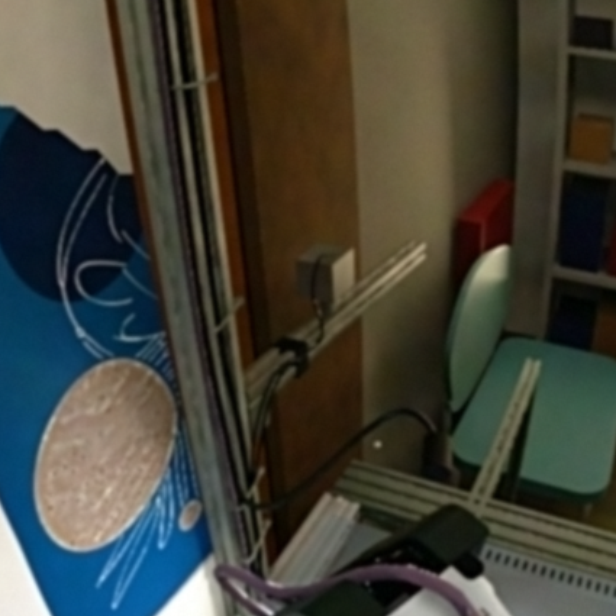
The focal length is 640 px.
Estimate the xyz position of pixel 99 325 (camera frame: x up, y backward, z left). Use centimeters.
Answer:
(-1.1, -49.5, 16.8)

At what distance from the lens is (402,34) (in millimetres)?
1260

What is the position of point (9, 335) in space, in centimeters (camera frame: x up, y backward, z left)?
(-1.4, -41.5, 21.0)

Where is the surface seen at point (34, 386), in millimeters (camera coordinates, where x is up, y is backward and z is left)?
(-54, -440, 204)

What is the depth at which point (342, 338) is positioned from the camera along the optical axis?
121.2 cm

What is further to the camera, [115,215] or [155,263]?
[155,263]

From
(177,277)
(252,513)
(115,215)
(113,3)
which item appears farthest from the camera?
(252,513)

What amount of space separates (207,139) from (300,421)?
0.677 meters

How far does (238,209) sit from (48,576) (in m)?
0.520

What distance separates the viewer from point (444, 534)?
25.4cm

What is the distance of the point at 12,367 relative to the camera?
16.53 inches

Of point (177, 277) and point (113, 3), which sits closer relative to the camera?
point (177, 277)

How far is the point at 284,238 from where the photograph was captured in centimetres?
95.1

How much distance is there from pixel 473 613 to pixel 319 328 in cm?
57.6

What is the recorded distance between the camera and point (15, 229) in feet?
1.337

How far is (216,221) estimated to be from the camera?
552 mm

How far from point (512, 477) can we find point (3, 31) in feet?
4.391

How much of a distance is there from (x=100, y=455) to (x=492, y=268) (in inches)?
50.92

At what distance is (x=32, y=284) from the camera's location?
1.405 ft

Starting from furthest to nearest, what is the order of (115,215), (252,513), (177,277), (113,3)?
(252,513), (113,3), (177,277), (115,215)

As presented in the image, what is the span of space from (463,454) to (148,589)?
1.066m

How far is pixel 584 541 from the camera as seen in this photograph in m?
0.810
